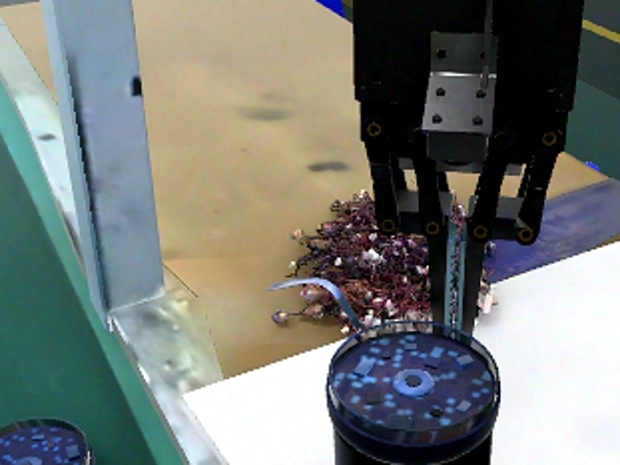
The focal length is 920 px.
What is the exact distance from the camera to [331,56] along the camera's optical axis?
0.982 meters

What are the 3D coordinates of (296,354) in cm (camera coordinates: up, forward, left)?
(-7.2, 55.0, 0.8)

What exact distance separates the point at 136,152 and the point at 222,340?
123 millimetres

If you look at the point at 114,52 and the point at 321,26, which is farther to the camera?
the point at 321,26

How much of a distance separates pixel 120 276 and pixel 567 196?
1.112 ft

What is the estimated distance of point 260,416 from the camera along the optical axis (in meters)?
0.504

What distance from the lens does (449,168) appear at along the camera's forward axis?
1.330 ft

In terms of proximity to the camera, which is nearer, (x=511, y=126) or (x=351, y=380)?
(x=351, y=380)

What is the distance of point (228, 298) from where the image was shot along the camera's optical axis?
23.77 inches

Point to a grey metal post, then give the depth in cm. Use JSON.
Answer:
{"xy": [132, 244], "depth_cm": 58.3}

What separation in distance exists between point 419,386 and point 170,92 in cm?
62.6

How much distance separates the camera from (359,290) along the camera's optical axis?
22.78 inches

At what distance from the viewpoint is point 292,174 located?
0.751m

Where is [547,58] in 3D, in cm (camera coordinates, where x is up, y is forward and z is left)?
(7.0, 36.9, -9.6)

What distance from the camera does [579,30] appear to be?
1.186ft

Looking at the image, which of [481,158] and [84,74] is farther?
[84,74]

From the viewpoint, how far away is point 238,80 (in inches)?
36.68

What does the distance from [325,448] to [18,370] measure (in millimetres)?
212
